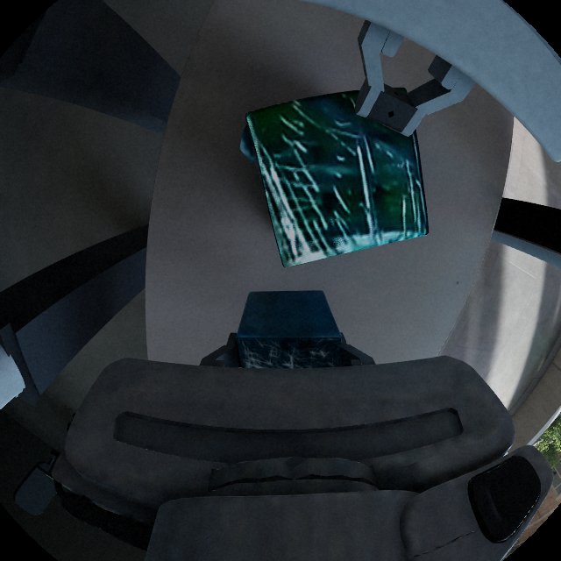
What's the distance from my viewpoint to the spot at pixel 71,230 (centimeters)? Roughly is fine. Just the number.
90
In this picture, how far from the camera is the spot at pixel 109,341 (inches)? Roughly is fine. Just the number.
45
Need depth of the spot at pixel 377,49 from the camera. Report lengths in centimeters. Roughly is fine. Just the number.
6
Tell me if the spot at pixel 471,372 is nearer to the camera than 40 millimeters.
nope
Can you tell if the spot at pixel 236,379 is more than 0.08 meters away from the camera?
yep
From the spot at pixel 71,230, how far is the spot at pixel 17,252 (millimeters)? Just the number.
623
